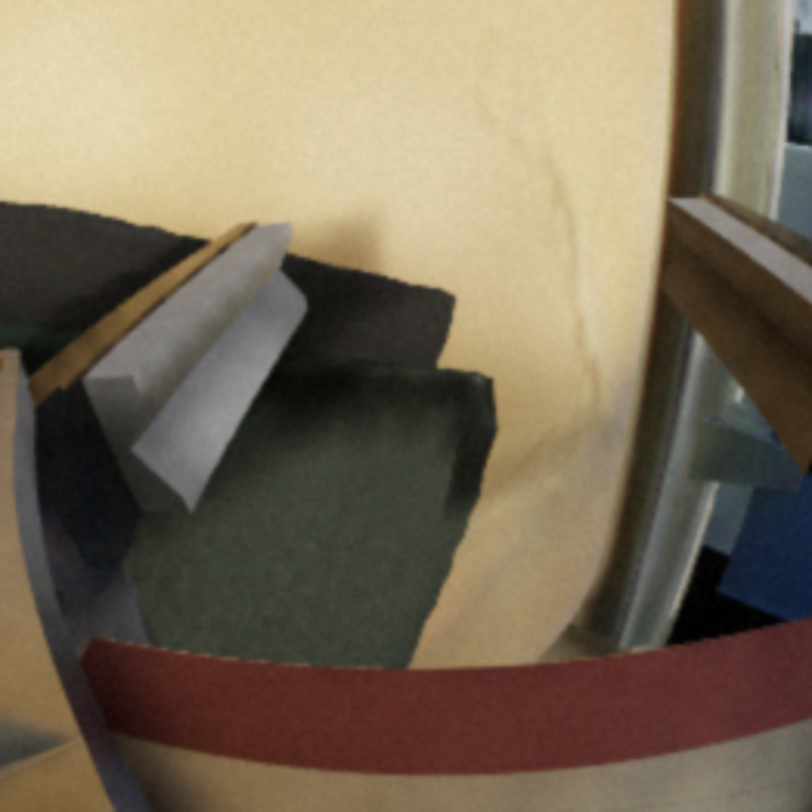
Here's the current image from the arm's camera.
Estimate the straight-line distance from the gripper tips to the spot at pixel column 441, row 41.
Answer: Roughly 8.4 cm.
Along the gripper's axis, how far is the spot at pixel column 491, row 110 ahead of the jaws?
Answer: 8.7 cm.
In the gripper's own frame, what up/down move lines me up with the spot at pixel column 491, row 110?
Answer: Up: 2.3 cm.
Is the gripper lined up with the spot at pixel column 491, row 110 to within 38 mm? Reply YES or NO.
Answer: YES
